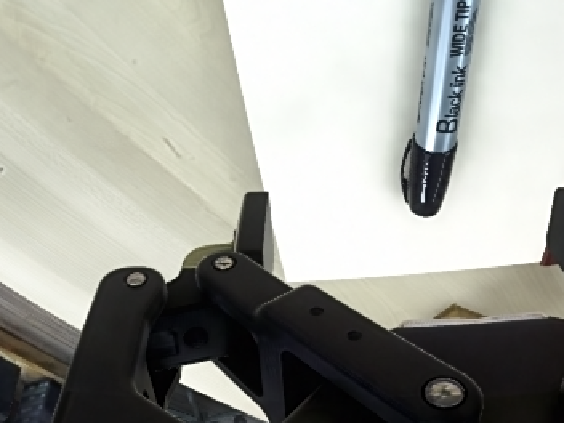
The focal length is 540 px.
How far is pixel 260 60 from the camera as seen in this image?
0.242 metres

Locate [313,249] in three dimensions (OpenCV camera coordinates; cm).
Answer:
(2.0, 2.4, 34.3)

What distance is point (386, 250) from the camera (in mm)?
341

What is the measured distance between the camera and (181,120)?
1.033ft

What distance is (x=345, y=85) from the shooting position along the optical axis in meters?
0.250

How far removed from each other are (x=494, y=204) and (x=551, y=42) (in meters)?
0.112

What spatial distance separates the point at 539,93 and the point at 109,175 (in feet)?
0.885

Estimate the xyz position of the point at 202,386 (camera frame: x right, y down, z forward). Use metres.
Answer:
(-0.093, 0.199, 0.587)

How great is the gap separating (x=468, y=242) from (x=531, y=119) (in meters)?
0.103

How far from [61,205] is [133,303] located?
0.999 feet

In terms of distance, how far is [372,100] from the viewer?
25.6cm

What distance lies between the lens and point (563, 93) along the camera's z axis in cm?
24.3

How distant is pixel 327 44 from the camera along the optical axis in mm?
234

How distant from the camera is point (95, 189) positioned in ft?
1.184

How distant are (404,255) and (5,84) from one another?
0.909ft

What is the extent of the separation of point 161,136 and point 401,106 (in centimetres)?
15.0

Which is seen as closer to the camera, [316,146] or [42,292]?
[316,146]

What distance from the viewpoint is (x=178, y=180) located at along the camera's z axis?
1.151 ft

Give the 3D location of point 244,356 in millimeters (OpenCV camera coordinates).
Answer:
(-9, 33, 120)
